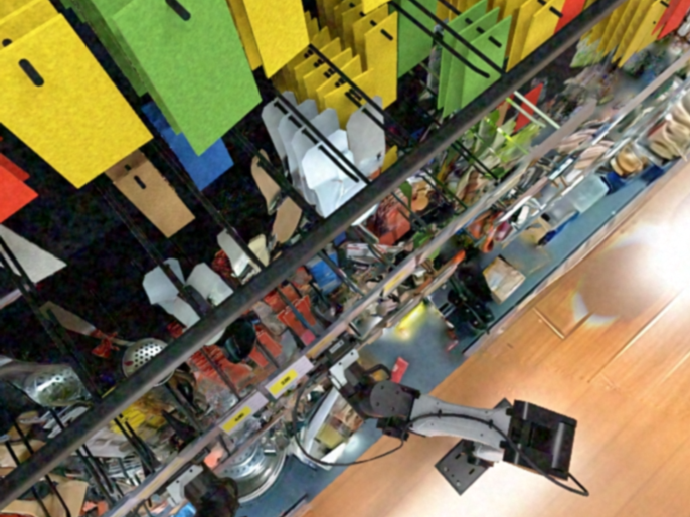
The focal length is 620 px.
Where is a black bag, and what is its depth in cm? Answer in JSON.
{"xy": [467, 287], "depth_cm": 176.6}
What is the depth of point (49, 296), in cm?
91.5
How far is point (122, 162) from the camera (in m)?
0.703
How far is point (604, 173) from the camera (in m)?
1.958
